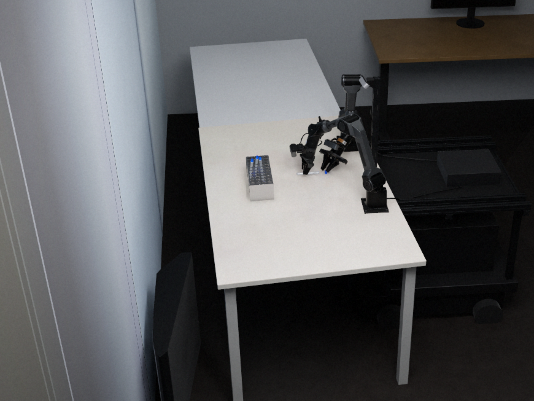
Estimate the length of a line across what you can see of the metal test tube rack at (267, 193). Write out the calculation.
True size ≈ 11.1 cm
Edge pixels: (248, 179), (271, 176)
Size in pixels = sqrt((271 - 248)^2 + (179 - 176)^2) = 23 px
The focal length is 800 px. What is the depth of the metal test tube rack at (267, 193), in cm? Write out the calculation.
Depth = focal length * true size / size in pixels = 800 * 11.1 / 23 = 386.1 cm
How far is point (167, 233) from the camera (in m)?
4.736
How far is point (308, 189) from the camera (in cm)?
377.0
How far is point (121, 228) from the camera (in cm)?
293.3
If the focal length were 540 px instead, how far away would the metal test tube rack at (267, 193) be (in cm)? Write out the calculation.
Depth = focal length * true size / size in pixels = 540 * 11.1 / 23 = 260.6 cm
